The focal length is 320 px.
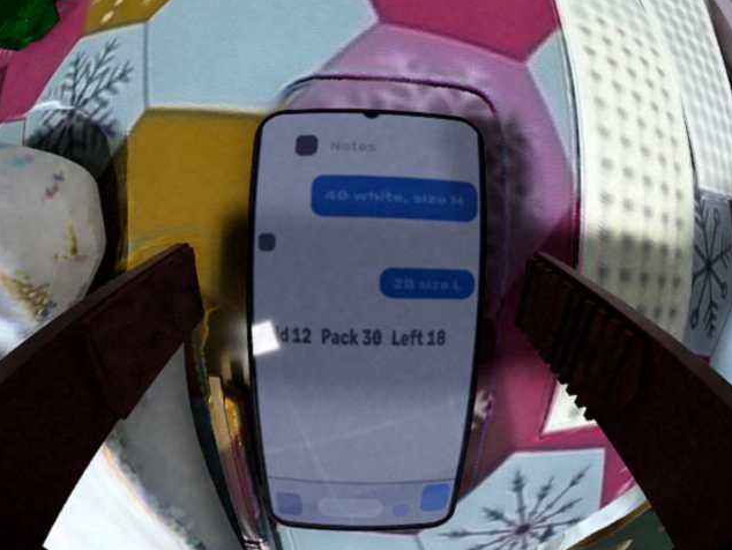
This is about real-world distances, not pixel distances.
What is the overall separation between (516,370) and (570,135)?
91 millimetres

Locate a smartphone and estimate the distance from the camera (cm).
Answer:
(350, 444), 9.1 cm

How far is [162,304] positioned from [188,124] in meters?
0.072

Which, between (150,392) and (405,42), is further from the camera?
(405,42)

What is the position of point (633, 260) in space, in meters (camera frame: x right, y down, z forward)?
(0.109, -0.006, 0.097)

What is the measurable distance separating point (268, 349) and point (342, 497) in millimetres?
60

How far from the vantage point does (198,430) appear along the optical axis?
99 millimetres

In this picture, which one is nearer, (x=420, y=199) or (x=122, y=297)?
(x=122, y=297)

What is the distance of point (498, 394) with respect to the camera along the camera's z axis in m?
0.100

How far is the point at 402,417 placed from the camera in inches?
3.59

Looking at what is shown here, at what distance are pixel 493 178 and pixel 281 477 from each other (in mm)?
125

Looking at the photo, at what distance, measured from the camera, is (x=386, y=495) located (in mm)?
93

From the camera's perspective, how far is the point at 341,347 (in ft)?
0.294

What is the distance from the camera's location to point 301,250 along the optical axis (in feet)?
0.289

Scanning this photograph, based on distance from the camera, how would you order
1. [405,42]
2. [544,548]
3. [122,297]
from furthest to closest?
[544,548] → [405,42] → [122,297]

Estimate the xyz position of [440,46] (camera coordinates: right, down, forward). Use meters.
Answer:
(0.027, -0.084, 0.094)

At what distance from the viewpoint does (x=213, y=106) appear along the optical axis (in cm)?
9.3

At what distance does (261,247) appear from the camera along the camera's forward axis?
8.8 cm
